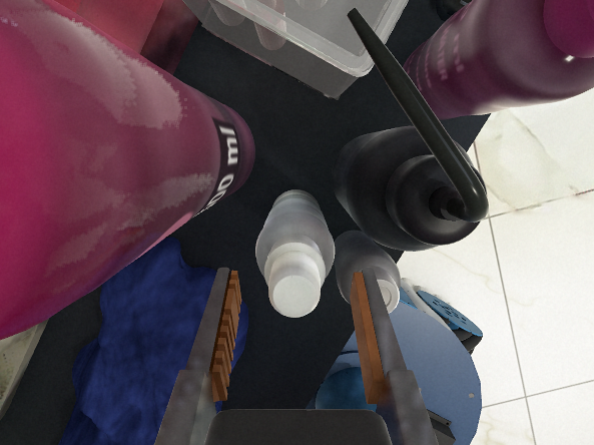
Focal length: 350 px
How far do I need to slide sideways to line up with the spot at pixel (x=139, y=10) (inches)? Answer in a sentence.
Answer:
Measured left/right from the fingertips, the spot at pixel (x=139, y=10) sits 3.1 inches to the left.
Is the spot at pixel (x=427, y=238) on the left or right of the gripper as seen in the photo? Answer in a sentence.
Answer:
For alignment with the spot at pixel (x=427, y=238), the direction of travel is right.
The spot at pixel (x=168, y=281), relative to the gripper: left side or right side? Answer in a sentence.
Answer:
Relative to my fingers, the spot at pixel (x=168, y=281) is on my left.
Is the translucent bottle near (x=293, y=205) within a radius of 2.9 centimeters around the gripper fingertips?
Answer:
No.
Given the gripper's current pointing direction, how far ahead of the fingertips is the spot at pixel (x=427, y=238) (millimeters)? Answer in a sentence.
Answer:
The remaining forward travel before the fingers are even with the spot at pixel (x=427, y=238) is 10 millimeters.
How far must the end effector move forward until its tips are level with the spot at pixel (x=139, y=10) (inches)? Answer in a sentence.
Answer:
For the fingertips to be even with the spot at pixel (x=139, y=10), the arm must advance 4.7 inches.
